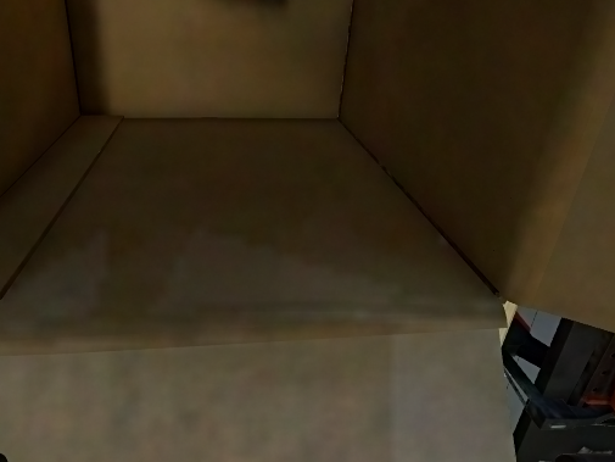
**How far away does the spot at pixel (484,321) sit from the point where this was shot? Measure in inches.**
approx. 6.5 inches

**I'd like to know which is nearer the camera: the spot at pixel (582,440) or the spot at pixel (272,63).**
the spot at pixel (272,63)

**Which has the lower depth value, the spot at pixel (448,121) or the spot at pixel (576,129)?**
the spot at pixel (576,129)

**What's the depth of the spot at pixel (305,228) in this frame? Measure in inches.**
approx. 8.4 inches

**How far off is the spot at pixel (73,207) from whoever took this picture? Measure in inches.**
approx. 8.7 inches

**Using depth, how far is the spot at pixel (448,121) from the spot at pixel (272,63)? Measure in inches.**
approx. 7.7 inches

